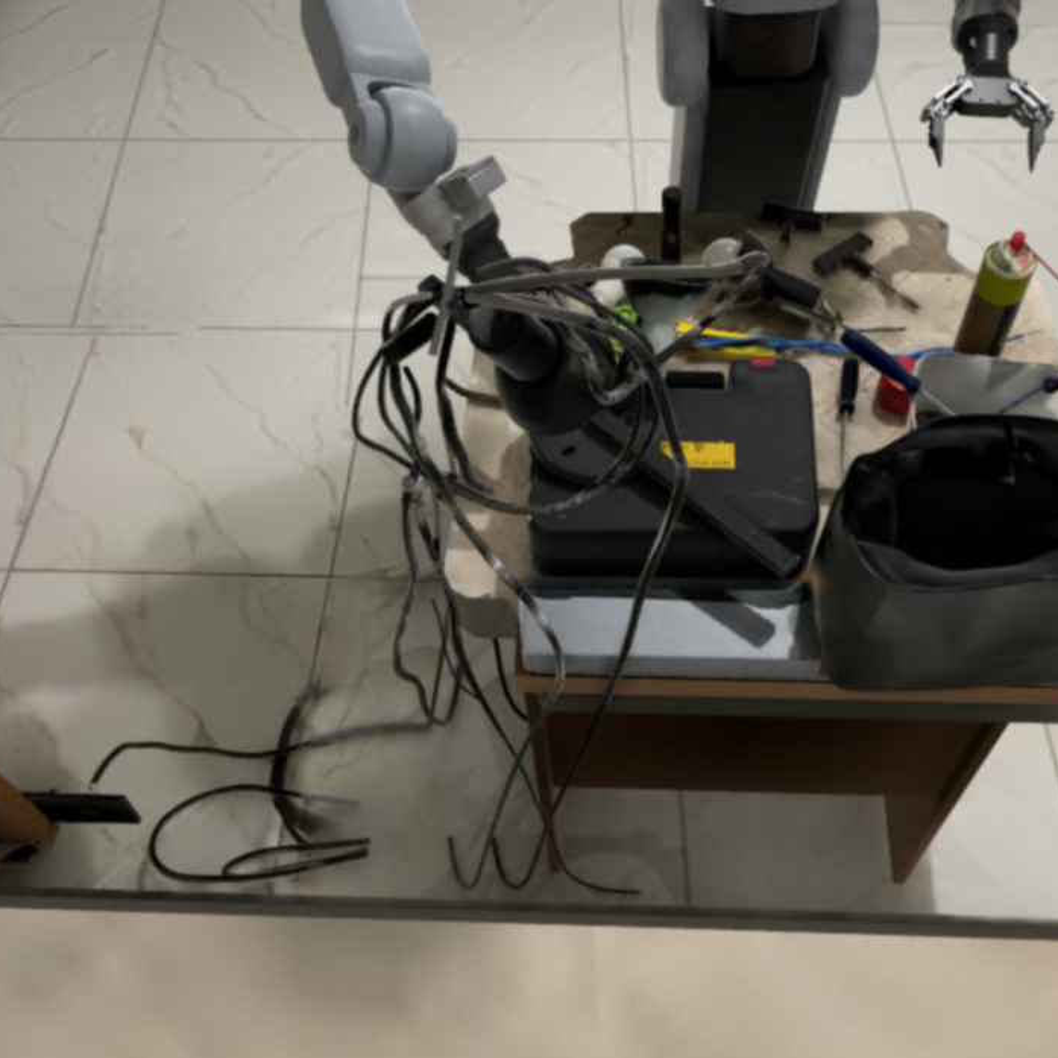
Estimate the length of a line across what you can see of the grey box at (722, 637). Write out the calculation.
Actual span ≈ 10.2 cm
Opposite edges: (722, 675), (724, 578)
Span in pixels = √((724 − 722)² + (675 − 578)²) = 97 px
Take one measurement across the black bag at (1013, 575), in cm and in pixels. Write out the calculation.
Actual span ≈ 27.2 cm
Opposite edges: (1003, 414), (1021, 684)
Span in pixels = √((1021 − 1003)² + (684 − 414)²) = 271 px
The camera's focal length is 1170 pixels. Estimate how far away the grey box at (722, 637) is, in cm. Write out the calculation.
Distance from the camera = focal length × actual span / span in pixels = 1170 × 10.2 / 97 = 123.0 cm
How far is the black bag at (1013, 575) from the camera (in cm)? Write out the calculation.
Distance from the camera = focal length × actual span / span in pixels = 1170 × 27.2 / 271 = 117.4 cm
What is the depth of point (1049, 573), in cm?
103.1
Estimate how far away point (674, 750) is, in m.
1.50
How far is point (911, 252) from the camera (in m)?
1.52
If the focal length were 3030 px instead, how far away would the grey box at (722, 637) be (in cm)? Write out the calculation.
Distance from the camera = focal length × actual span / span in pixels = 3030 × 10.2 / 97 = 318.6 cm
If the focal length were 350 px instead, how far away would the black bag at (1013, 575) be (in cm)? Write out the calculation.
Distance from the camera = focal length × actual span / span in pixels = 350 × 27.2 / 271 = 35.1 cm
